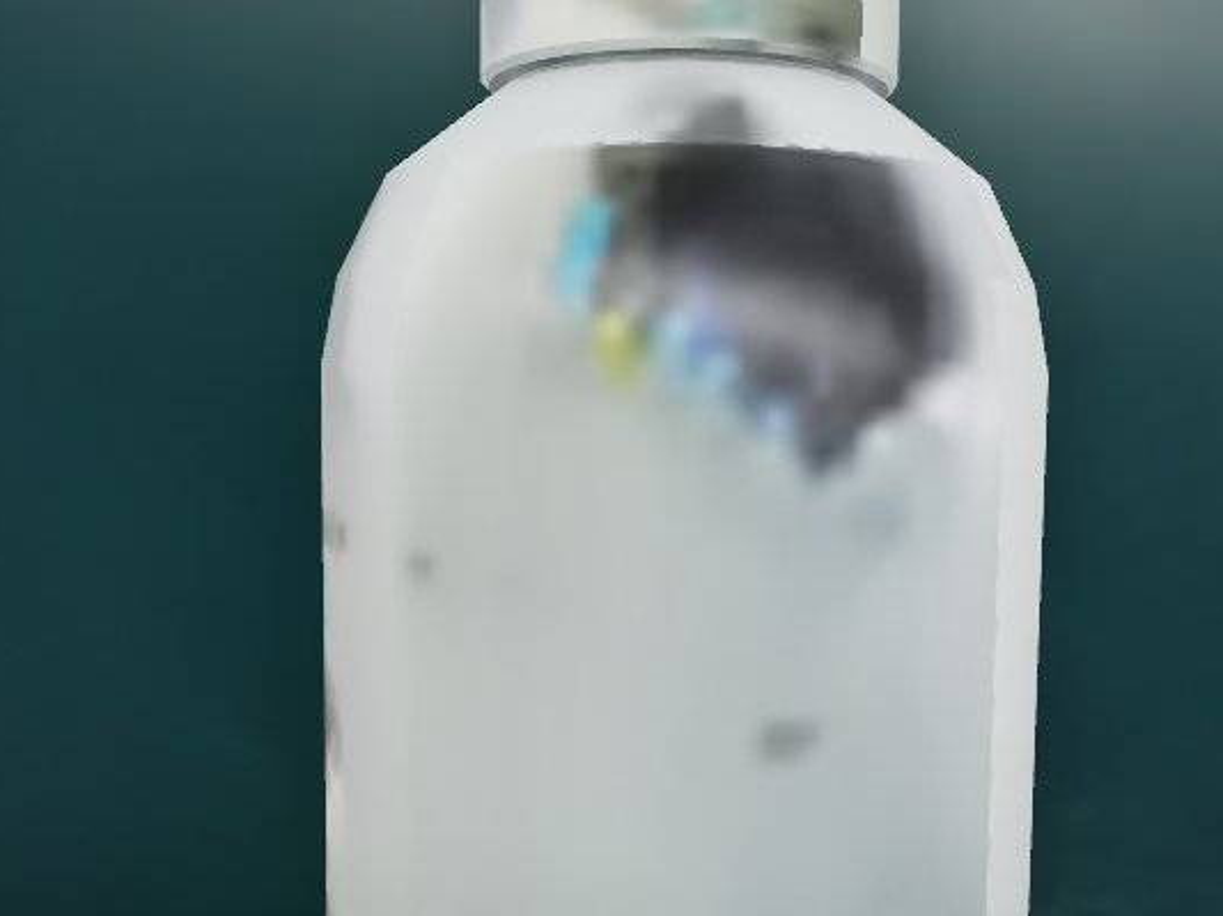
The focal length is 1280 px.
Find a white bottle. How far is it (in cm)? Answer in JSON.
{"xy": [751, 338], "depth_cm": 6.4}
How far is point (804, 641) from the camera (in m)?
0.065
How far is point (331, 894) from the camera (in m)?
0.080
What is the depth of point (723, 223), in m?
0.065
